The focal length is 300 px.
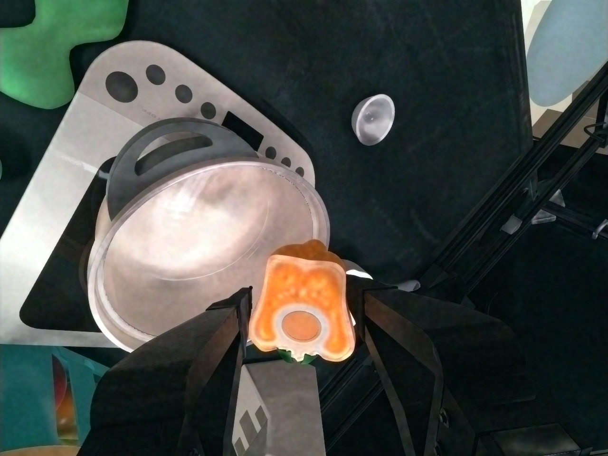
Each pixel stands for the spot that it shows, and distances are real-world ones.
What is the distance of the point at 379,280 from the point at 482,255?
0.984 ft

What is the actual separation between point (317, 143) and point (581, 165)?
0.60 m

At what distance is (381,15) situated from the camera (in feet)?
0.72

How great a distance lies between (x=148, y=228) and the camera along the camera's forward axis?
0.558 feet

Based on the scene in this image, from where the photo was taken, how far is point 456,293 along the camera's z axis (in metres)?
0.51

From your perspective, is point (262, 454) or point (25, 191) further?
point (262, 454)

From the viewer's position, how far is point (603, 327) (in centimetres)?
48.2

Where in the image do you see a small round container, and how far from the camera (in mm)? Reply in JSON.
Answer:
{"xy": [370, 115], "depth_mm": 255}

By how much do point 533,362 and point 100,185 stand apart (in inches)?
27.03

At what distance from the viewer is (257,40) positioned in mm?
184

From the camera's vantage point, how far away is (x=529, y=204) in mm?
585

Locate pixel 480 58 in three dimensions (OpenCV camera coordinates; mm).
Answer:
(173, -165, 297)

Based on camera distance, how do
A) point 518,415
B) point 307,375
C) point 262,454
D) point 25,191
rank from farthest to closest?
1. point 307,375
2. point 262,454
3. point 25,191
4. point 518,415

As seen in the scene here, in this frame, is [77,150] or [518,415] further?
[77,150]

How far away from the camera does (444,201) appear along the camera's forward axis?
1.324 feet

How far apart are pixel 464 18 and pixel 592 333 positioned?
0.53 meters

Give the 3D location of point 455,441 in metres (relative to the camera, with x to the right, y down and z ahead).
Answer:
(0.033, 0.047, 0.067)

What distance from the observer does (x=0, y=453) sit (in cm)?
10.8
